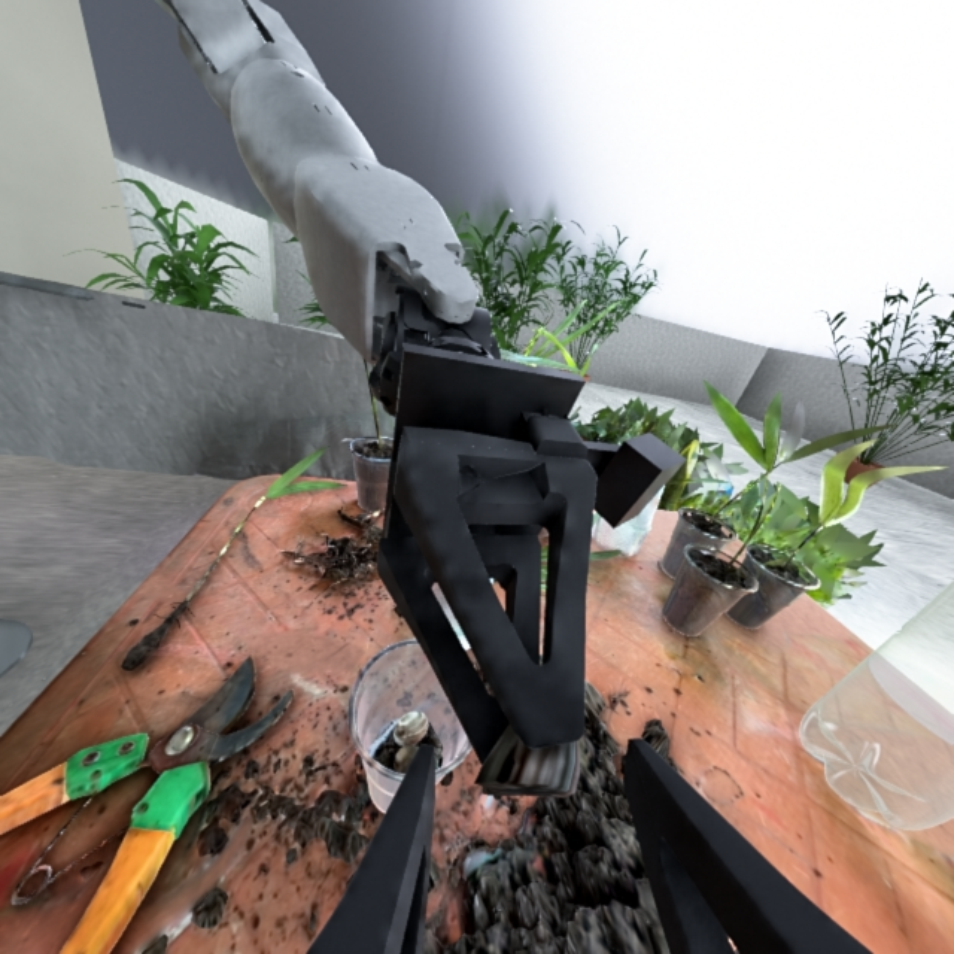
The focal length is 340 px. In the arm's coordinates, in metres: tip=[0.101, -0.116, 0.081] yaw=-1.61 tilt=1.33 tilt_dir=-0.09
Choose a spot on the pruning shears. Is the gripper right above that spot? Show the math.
Pruning shears: pixel (193, 760)
Where the gripper would land: (516, 784)
Error right in the picture ~ -0.148 m
Error up in the picture ~ 0.061 m
Picture right, in the arm's axes = (cos(yaw), sin(yaw)) = (cos(-1.61), sin(-1.61)) = (-0.039, -0.999)
Picture up, in the arm's axes = (-sin(yaw), cos(yaw)) = (0.999, -0.039)
Move = error right * picture right + error up * picture up = -0.148 * (-0.039, -0.999) + 0.061 * (0.999, -0.039) = (0.067, 0.145) m
New position = tip + move = (0.101, -0.116) + (0.067, 0.145) = (0.168, 0.029) m
Length of the move = sqrt(0.067**2 + 0.145**2) = 0.160 m
Lined up (within 0.02 m)? 0.160 >= 0.02, so no
